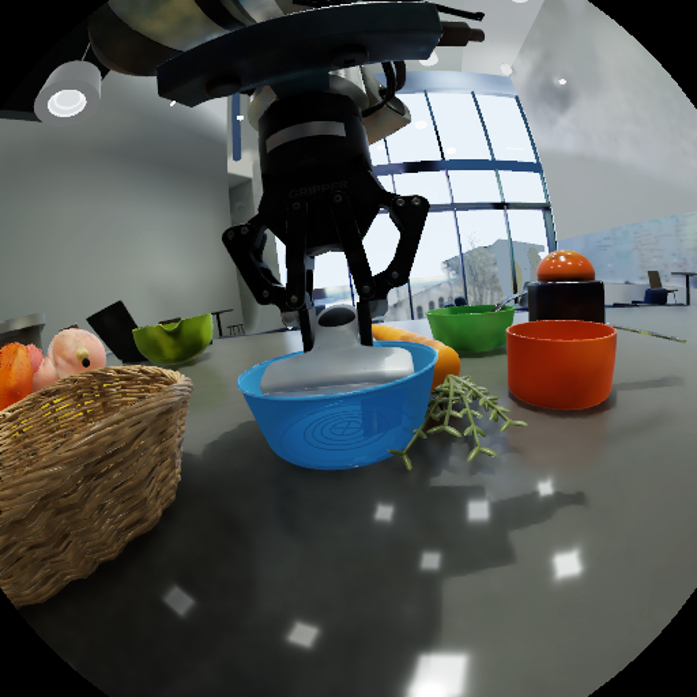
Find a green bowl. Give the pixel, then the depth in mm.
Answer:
[183, 336], 486 mm

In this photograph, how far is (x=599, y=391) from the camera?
135 mm

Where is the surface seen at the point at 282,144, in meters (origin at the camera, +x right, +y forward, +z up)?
(-0.038, 0.135, 0.116)

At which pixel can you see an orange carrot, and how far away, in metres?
[448, 370], 0.197 metres

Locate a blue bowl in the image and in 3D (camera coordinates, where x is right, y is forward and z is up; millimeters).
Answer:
[379, 426], at (14, 126, -35)

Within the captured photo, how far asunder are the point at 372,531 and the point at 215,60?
209mm

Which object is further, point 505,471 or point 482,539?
point 505,471

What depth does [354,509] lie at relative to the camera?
10.7cm

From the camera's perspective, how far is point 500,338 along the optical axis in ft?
0.999

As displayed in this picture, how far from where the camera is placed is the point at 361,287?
0.169 meters

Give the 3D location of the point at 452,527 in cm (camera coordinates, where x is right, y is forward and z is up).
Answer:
(3.8, 8.8, -6.5)

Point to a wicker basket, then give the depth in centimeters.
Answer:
(83, 504), 5.1 centimeters

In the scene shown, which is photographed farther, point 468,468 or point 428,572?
point 468,468

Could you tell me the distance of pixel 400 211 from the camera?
15.8 cm

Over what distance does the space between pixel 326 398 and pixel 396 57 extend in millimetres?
172

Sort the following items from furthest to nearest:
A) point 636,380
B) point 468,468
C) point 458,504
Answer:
point 636,380 > point 468,468 > point 458,504

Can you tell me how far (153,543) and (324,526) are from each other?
0.249 ft

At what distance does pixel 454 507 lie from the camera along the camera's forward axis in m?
0.098

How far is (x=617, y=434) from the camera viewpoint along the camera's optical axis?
0.346 feet

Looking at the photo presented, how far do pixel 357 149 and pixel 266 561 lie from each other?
8.12 inches

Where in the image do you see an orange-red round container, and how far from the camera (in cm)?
(560, 379), 14.4 cm

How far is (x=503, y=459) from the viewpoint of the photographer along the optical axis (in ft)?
0.396
